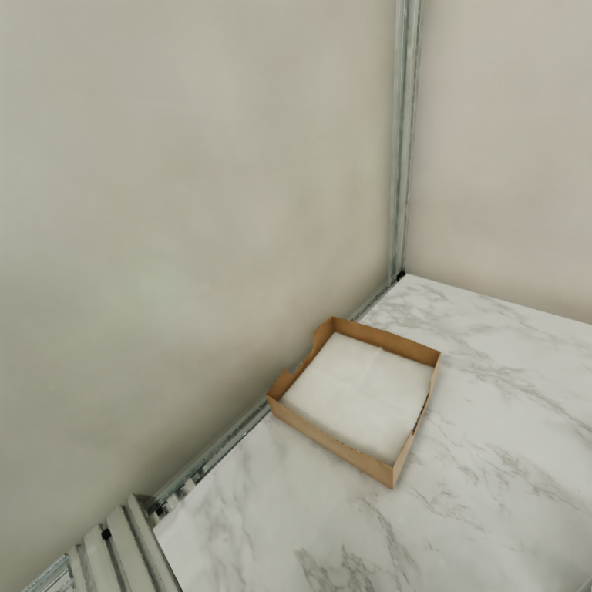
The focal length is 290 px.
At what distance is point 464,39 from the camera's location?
46.9 cm

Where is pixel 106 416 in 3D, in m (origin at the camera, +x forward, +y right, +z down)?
(0.358, -0.235, 0.150)

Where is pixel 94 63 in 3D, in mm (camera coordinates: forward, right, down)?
(248, -173, -200)

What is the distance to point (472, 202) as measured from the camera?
586 millimetres

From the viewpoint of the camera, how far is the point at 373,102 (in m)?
0.522

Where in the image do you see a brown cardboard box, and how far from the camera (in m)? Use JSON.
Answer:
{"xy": [320, 339], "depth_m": 0.566}

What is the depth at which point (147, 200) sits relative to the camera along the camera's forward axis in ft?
1.023

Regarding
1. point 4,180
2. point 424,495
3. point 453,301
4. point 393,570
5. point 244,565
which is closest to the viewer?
point 4,180

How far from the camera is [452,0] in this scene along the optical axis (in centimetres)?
45.5

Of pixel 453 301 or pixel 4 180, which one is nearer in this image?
pixel 4 180

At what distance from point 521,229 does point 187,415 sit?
0.687 m

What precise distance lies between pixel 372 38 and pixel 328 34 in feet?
0.368

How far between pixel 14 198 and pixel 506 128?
675mm

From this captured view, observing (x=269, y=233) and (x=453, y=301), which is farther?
(x=453, y=301)

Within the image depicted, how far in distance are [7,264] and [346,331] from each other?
0.489 metres

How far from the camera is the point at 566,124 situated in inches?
17.31

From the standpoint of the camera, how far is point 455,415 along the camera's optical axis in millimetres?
437

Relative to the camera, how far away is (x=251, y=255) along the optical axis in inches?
17.24
